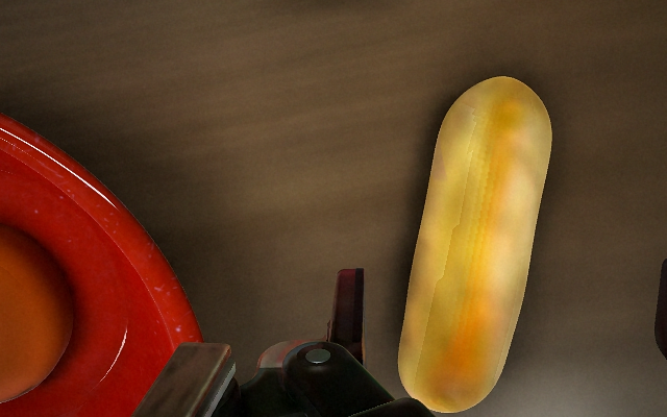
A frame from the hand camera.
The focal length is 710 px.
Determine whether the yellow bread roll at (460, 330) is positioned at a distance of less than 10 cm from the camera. no
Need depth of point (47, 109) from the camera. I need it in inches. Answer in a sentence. The range from the camera to point (47, 109) is 8 in.
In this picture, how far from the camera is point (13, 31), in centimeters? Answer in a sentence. The range from the camera to point (13, 31) is 20 cm.
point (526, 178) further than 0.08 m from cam yes
